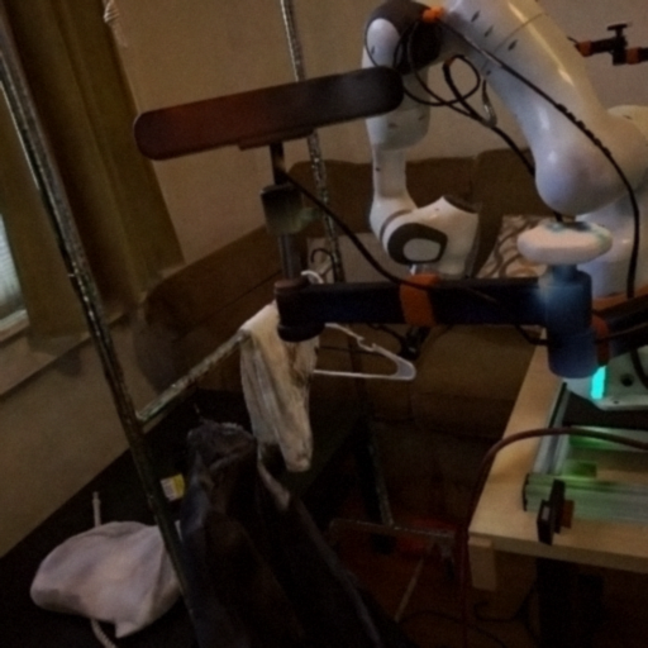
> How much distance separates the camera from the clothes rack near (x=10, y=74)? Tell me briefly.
The clothes rack near (x=10, y=74) sits about 2.6 ft away.
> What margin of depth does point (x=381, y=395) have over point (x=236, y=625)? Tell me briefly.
2.8 ft behind.
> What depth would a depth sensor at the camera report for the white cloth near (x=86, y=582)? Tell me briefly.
That's 4.0 ft.
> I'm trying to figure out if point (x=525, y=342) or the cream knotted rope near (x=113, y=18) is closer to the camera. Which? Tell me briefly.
the cream knotted rope near (x=113, y=18)
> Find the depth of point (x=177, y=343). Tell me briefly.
It's roughly 7.2 ft from the lens.
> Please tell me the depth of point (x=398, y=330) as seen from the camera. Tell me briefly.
7.0 ft from the camera.
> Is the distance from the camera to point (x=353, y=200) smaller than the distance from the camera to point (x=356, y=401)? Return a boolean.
false
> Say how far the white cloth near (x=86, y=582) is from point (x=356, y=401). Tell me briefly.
I get 2.6 ft.
